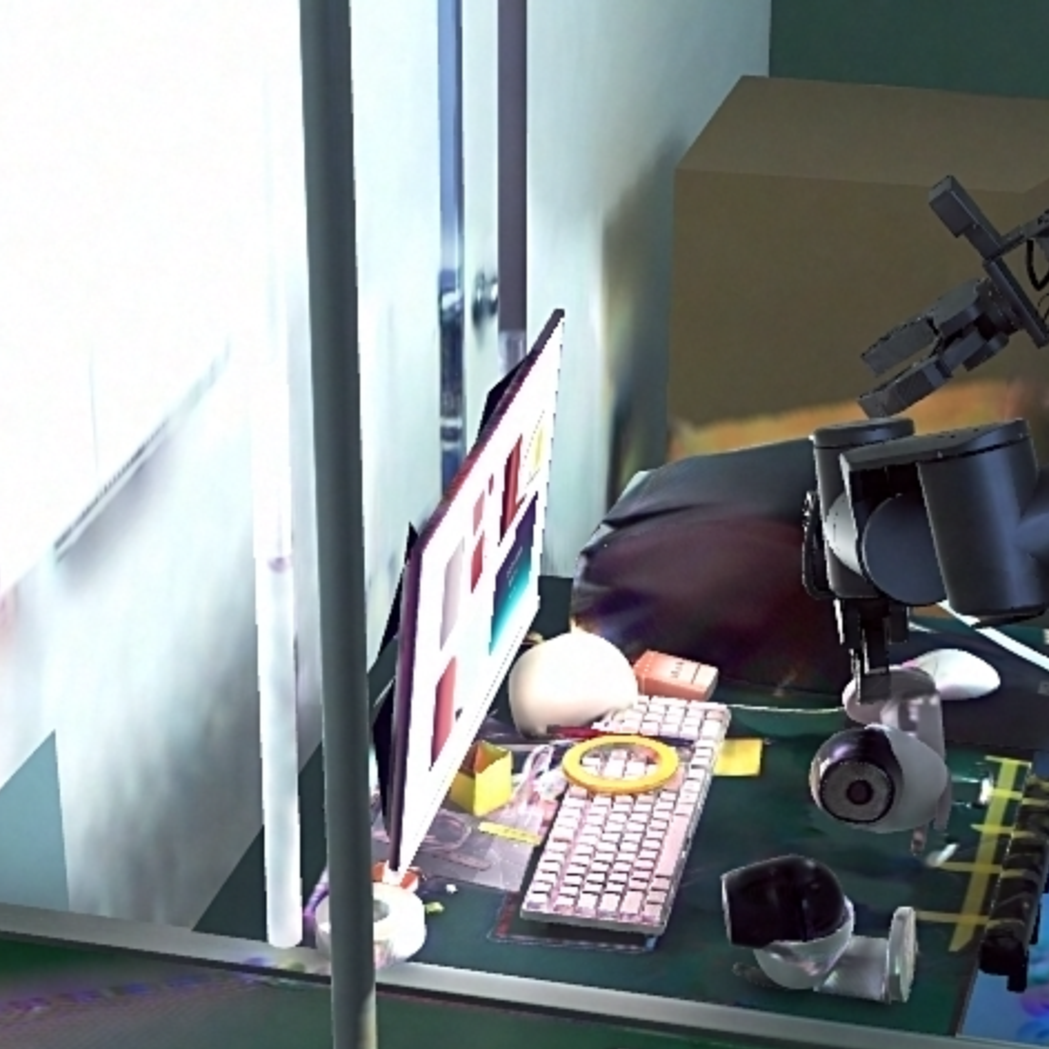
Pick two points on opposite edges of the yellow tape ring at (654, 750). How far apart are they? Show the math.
Physical size ≈ 10.5 cm
Opposite edges: (562, 765), (677, 765)
Size in pixels = 677 - 562 = 115 px
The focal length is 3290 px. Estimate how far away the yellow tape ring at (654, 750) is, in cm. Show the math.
Depth = focal length × physical size / size in pixels = 3290 × 10.5 / 115 = 300.4 cm
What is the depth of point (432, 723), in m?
2.790
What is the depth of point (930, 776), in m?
2.671
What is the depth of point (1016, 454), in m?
2.142
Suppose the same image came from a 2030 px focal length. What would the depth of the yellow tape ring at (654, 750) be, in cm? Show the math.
Depth = focal length × physical size / size in pixels = 2030 × 10.5 / 115 = 185.3 cm
